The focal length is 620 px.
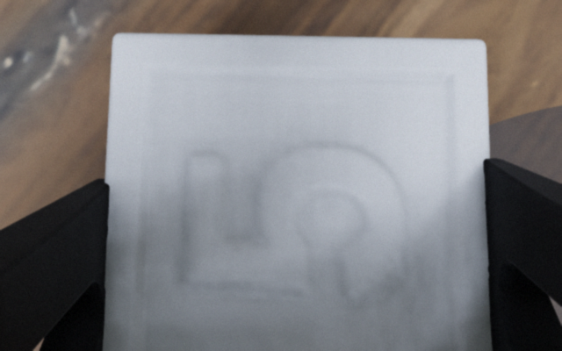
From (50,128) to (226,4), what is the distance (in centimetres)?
6.2

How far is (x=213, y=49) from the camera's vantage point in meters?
0.08

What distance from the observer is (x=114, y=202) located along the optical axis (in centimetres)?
8.0

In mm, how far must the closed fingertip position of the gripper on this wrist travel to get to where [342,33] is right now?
106

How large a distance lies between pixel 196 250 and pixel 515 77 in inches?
5.31

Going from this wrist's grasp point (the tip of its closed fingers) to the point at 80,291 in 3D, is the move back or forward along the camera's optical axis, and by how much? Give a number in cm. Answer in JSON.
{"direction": "back", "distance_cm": 1.9}

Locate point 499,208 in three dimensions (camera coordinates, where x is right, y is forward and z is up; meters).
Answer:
(0.027, 0.076, -0.004)

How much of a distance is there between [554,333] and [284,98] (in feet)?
0.14

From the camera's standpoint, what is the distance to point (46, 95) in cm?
17.9

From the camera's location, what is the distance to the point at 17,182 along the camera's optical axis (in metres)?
0.17

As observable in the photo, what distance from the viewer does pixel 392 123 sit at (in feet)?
0.27

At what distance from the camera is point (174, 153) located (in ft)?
0.27

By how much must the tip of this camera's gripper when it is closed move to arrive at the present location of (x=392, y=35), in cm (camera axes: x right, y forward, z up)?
(3.0, 9.4, 4.5)

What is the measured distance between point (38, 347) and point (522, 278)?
13.7 centimetres

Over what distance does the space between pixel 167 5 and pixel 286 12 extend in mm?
35

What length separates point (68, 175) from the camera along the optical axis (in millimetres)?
176

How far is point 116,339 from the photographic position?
78 millimetres

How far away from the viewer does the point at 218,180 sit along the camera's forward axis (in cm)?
8.1

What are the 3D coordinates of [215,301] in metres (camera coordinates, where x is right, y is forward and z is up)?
(-0.008, 0.080, -0.016)

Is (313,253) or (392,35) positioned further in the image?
(392,35)

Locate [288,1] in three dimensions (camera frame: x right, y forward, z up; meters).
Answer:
(0.002, 0.184, 0.052)

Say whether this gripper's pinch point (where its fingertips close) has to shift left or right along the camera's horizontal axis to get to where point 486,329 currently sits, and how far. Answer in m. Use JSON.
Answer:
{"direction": "right", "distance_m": 0.024}

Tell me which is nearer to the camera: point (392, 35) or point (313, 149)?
point (313, 149)

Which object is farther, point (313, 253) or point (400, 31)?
point (400, 31)

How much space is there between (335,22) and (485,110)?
108 mm
